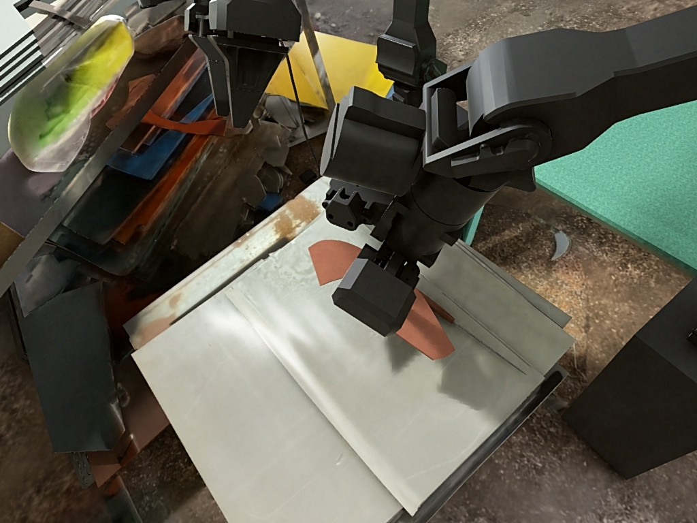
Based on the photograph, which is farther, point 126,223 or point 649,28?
point 126,223

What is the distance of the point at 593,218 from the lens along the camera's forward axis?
2.658 feet

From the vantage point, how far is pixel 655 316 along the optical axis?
0.596 m

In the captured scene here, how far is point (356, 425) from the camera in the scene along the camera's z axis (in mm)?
533

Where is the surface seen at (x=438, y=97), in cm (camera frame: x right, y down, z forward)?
(5.9, -10.9, 32.4)

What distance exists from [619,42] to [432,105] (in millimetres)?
112

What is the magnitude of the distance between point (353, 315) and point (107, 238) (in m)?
0.682

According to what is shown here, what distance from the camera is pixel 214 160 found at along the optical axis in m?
1.094

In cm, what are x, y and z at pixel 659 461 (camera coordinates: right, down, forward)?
(45.7, 29.3, 71.6)

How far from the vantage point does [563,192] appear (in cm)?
81.7

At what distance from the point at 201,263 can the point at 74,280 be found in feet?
0.955

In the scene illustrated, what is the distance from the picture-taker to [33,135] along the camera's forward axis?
63.1cm

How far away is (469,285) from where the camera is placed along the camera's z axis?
2.001 ft

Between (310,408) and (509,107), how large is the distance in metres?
0.403

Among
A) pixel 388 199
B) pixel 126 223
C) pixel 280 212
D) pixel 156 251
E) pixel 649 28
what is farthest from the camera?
pixel 156 251

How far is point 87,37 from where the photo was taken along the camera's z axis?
2.242 ft

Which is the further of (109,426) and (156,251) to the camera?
(156,251)
